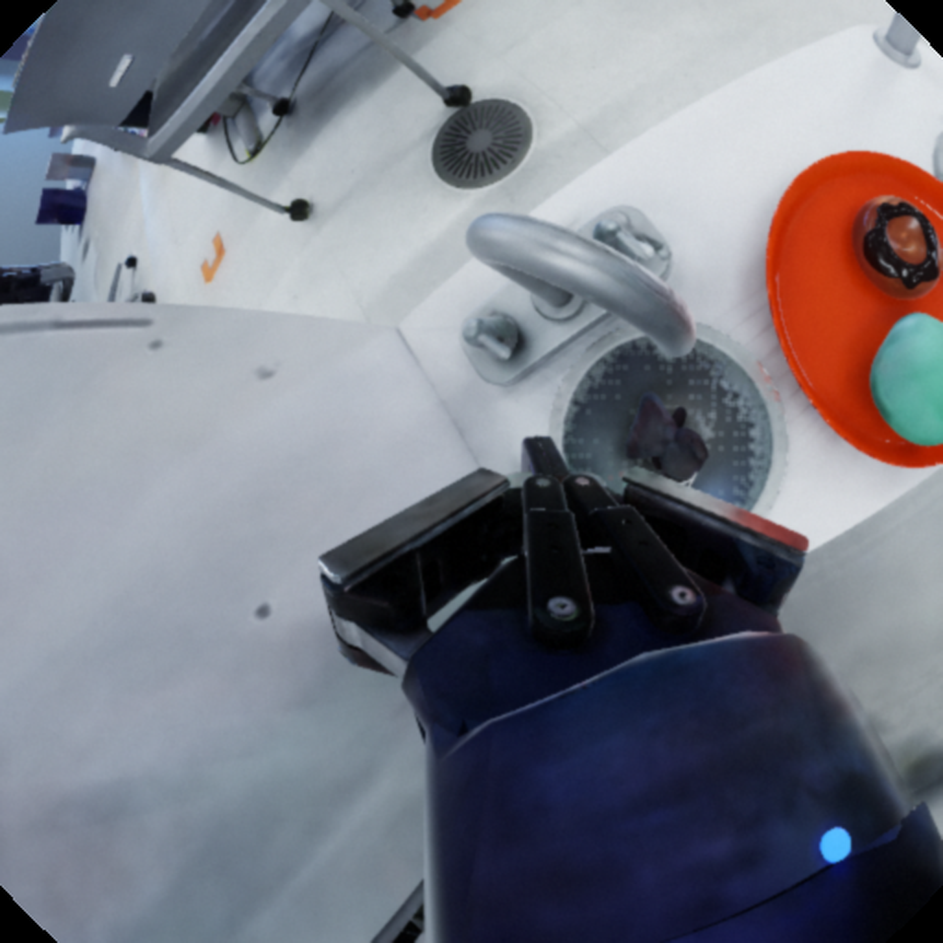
If you compare the dark toy at pixel (682,455) and the toy tap knob at pixel (494,345), the one nearest the gripper jaws is the toy tap knob.
To aim directly at the toy faucet at pixel (557,312), the end effector must shift, in its own camera frame, up.
The TCP must translate sideways to align with the toy faucet at pixel (557,312), by 3.1 cm right.
From the hand's current position, the spot at (214,409) is to the left.
